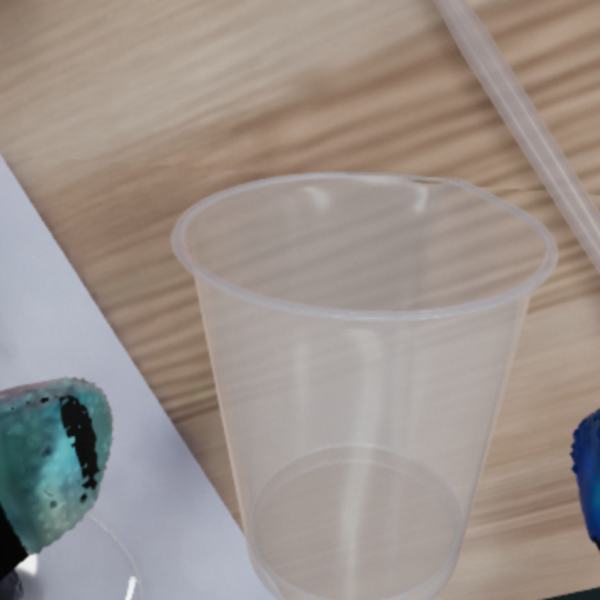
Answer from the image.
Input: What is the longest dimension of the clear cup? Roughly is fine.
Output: 11 cm
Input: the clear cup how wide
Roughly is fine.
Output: 6 cm
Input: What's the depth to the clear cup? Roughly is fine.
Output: 17 cm
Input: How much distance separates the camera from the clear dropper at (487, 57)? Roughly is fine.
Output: 14 cm
